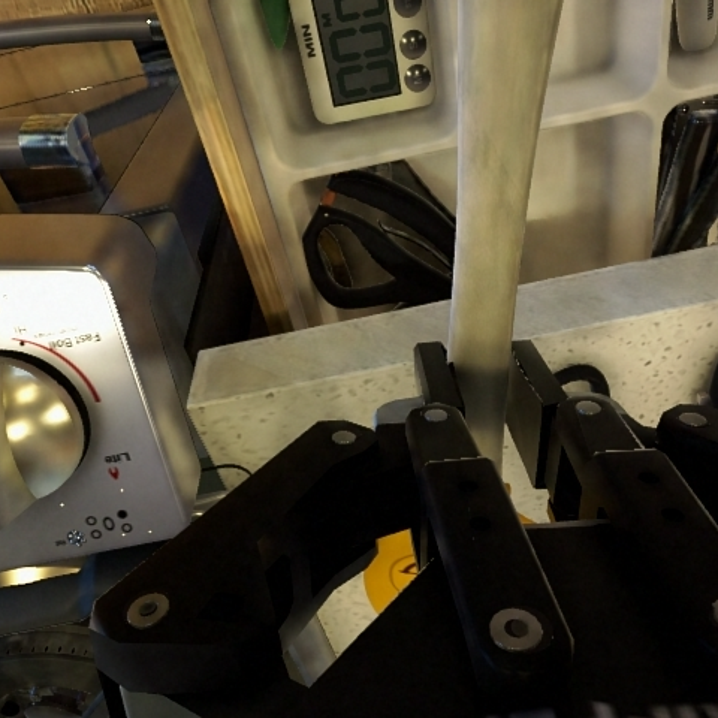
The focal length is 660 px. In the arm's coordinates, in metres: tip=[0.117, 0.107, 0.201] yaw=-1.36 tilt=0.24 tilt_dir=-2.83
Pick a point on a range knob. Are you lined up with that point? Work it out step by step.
Range knob: at (24, 433)
Spot straight below the gripper: (397, 142)
Error right in the image ≈ -0.138 m
Error up in the image ≈ -0.039 m
Image right, in the arm's axes = (cos(yaw), sin(yaw)) = (cos(-1.36), sin(-1.36)) = (0.209, -0.978)
Image up, in the arm's axes = (-sin(yaw), cos(yaw)) = (0.978, 0.209)
Move = error right × image right + error up × image up = -0.138 × (0.209, -0.978) + (-0.039) × (0.978, 0.209) = (-0.067, 0.127) m
New position = tip + move = (0.117, 0.107) + (-0.067, 0.127) = (0.050, 0.234) m
Length of the move = √((-0.067)² + 0.127²) = 0.144 m
Lined up (within 0.02 m)? 0.144 ≥ 0.02, so no
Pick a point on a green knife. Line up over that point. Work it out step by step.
Green knife: at (278, 23)
Spot straight below the gripper: (397, 142)
Error right in the image ≈ -0.053 m
Error up in the image ≈ 0.048 m
Image right, in the arm's axes = (cos(yaw), sin(yaw)) = (cos(-1.36), sin(-1.36)) = (0.209, -0.978)
Image up, in the arm's axes = (-sin(yaw), cos(yaw)) = (0.978, 0.209)
Move = error right × image right + error up × image up = -0.053 × (0.209, -0.978) + 0.048 × (0.978, 0.209) = (0.036, 0.062) m
New position = tip + move = (0.117, 0.107) + (0.036, 0.062) = (0.153, 0.169) m
Length of the move = √(0.036² + 0.062²) = 0.072 m
Already lined up (within 0.02 m)? 0.072 ≥ 0.02, so no
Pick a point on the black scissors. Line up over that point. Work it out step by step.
Black scissors: at (398, 264)
Spot straight below the gripper: (397, 142)
Error right in the image ≈ 0.000 m
Error up in the image ≈ -0.066 m
Image right, in the arm's axes = (cos(yaw), sin(yaw)) = (cos(-1.36), sin(-1.36)) = (0.209, -0.978)
Image up, in the arm's axes = (-sin(yaw), cos(yaw)) = (0.978, 0.209)
Move = error right × image right + error up × image up = 0.000 × (0.209, -0.978) + (-0.066) × (0.978, 0.209) = (-0.065, -0.014) m
New position = tip + move = (0.117, 0.107) + (-0.065, -0.014) = (0.052, 0.093) m
Length of the move = √((-0.065)² + (-0.014)²) = 0.066 m
Already lined up (within 0.02 m)? 0.066 ≥ 0.02, so no
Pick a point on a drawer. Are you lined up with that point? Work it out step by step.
Drawer: at (214, 103)
Spot straight below the gripper: (397, 142)
Error right in the image ≈ -0.076 m
Error up in the image ≈ 0.035 m
Image right, in the arm's axes = (cos(yaw), sin(yaw)) = (cos(-1.36), sin(-1.36)) = (0.209, -0.978)
Image up, in the arm's axes = (-sin(yaw), cos(yaw)) = (0.978, 0.209)
Move = error right × image right + error up × image up = -0.076 × (0.209, -0.978) + 0.035 × (0.978, 0.209) = (0.018, 0.082) m
New position = tip + move = (0.117, 0.107) + (0.018, 0.082) = (0.135, 0.189) m
Length of the move = √(0.018² + 0.082²) = 0.084 m
Lined up (within 0.02 m)? 0.084 ≥ 0.02, so no
